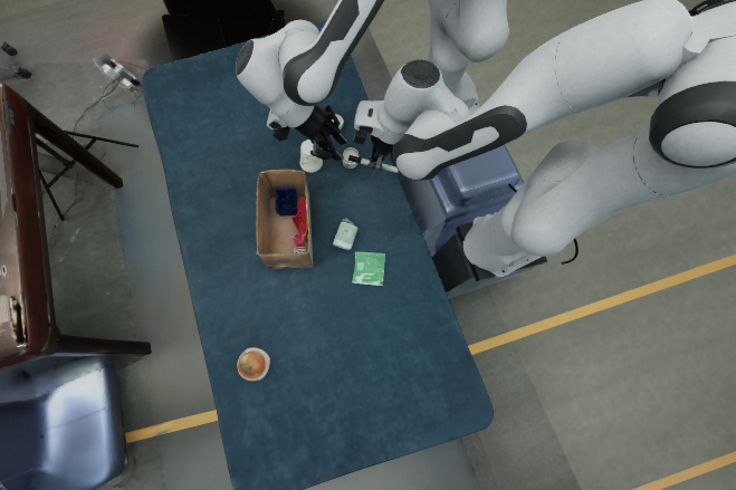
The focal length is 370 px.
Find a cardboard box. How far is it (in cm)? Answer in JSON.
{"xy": [277, 239], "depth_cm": 110.5}
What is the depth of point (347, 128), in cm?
120.0
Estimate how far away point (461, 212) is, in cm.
117.0
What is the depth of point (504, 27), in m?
0.802
